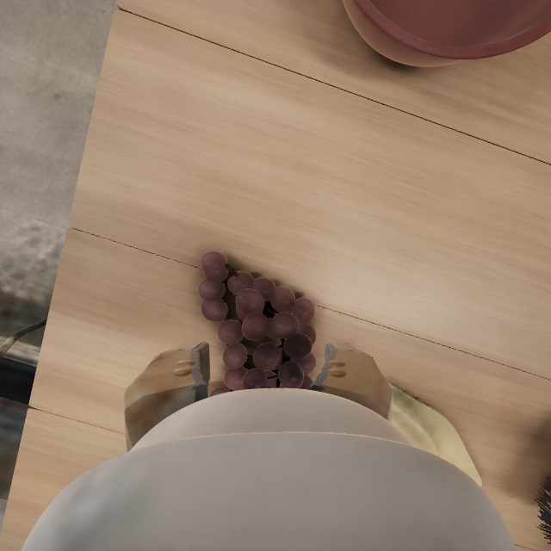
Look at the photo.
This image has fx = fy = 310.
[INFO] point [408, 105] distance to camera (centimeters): 20.8
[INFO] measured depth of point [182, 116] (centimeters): 21.0
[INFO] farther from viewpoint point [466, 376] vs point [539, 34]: point [466, 376]
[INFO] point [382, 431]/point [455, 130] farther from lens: point [455, 130]
